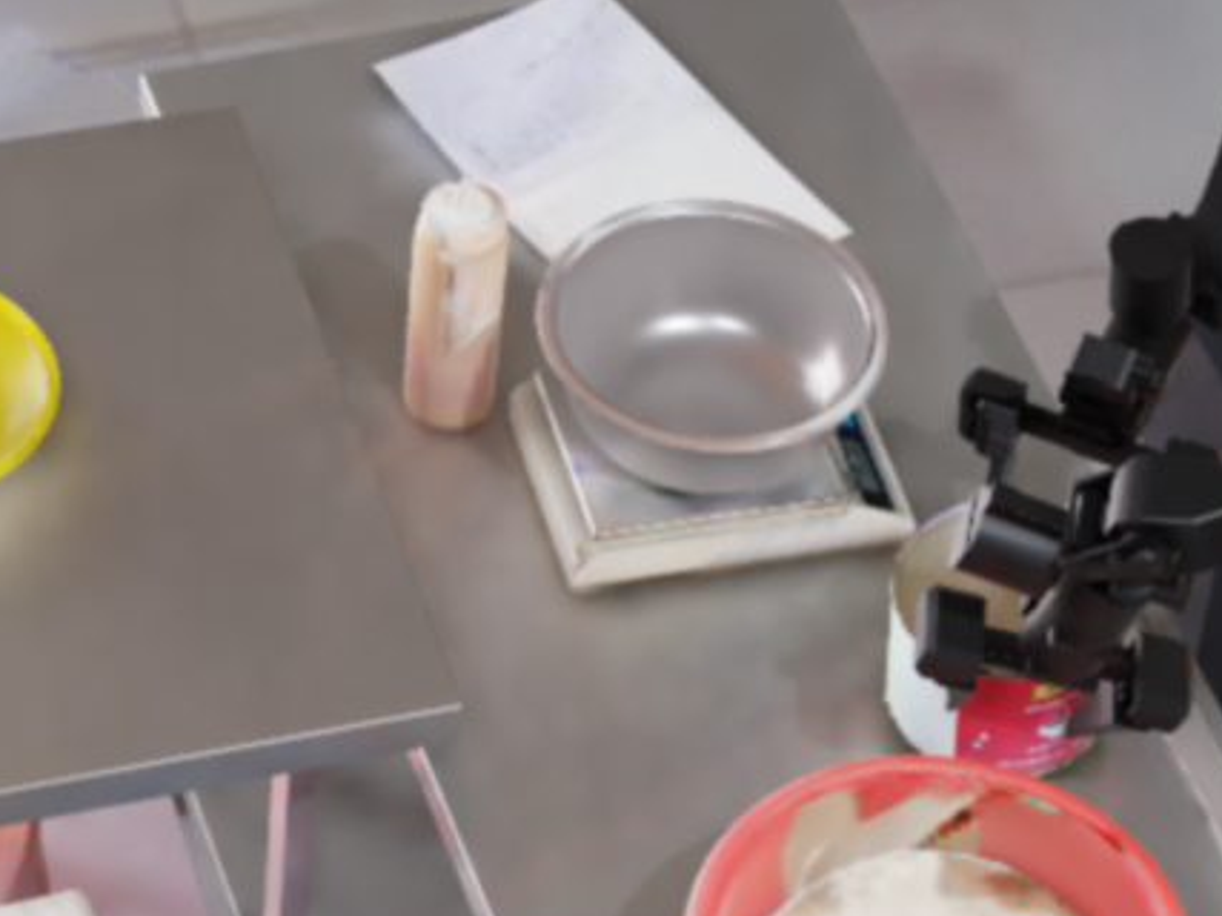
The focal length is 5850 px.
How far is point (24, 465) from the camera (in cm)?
396.2
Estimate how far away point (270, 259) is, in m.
4.125
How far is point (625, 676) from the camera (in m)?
3.998
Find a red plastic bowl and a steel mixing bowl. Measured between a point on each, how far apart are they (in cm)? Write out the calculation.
Red plastic bowl: at (1054, 845), depth ≈ 379.6 cm
Steel mixing bowl: at (682, 310), depth ≈ 414.1 cm
Offset across the image ≈ 42.7 cm
Depth offset = 414.1 - 379.6 = 34.5 cm
Total distance = √(offset across the image² + depth offset²) = √(42.7² + 34.5²) = 54.9 cm
